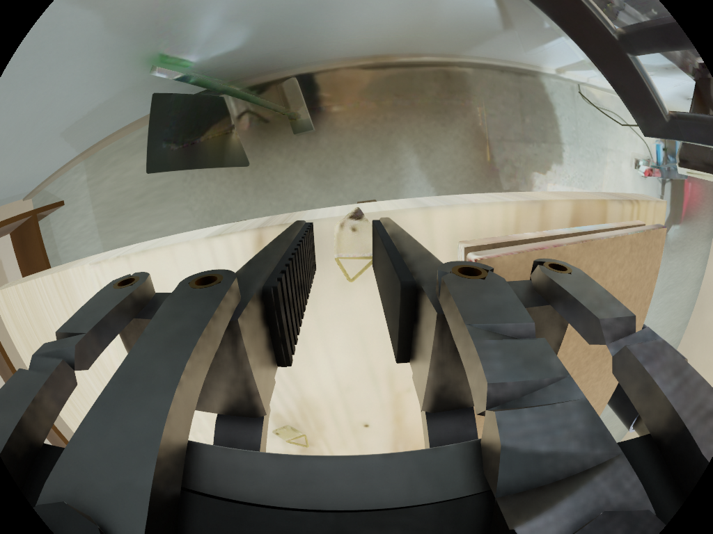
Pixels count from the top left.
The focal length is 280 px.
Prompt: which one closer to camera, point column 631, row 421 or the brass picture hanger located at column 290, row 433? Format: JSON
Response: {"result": "brass picture hanger located at column 290, row 433"}

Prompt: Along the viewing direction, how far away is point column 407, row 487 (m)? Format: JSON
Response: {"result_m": 0.016}

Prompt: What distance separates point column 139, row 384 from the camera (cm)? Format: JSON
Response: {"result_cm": 1.8}

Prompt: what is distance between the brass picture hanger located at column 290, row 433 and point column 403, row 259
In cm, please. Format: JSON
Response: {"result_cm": 15.6}

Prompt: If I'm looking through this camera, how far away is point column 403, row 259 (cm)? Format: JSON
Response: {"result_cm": 6.5}

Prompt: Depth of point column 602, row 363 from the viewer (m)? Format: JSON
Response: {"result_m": 0.107}

